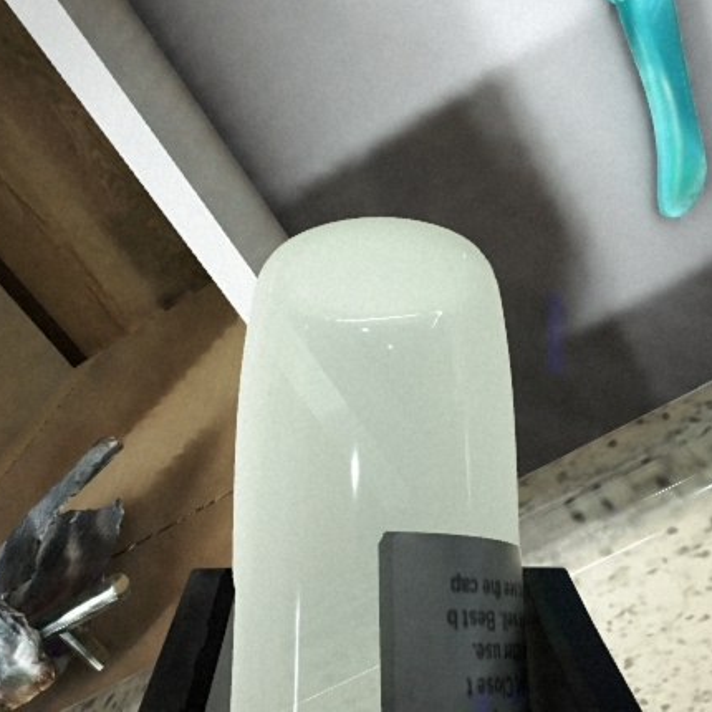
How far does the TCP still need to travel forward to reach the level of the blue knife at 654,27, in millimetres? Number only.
174
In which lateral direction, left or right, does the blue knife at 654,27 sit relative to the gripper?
right
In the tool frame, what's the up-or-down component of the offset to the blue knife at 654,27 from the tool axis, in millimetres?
122 up
